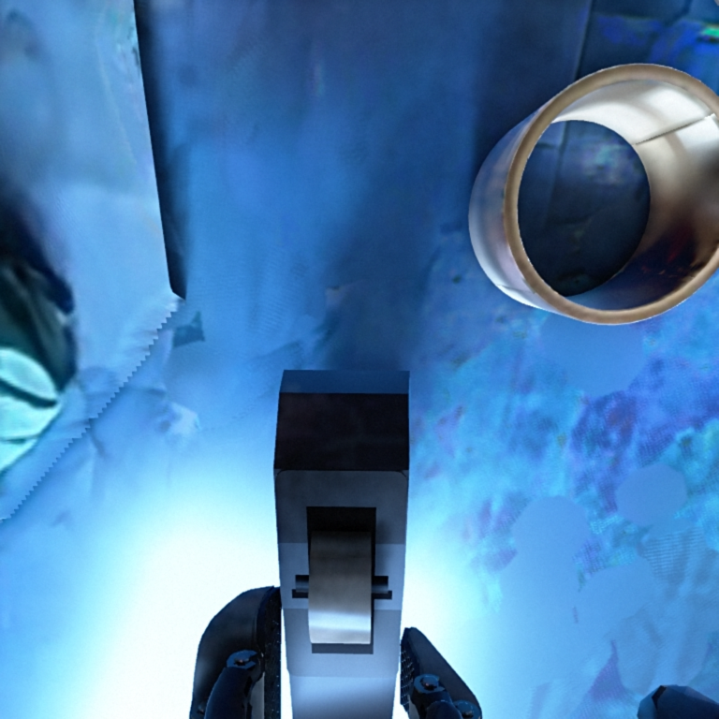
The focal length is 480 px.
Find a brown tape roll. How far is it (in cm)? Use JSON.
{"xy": [648, 117], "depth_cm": 17.8}
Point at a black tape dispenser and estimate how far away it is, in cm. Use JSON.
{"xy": [354, 461], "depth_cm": 14.8}
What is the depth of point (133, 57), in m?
0.18
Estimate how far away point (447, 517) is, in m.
0.25
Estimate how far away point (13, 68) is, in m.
0.18
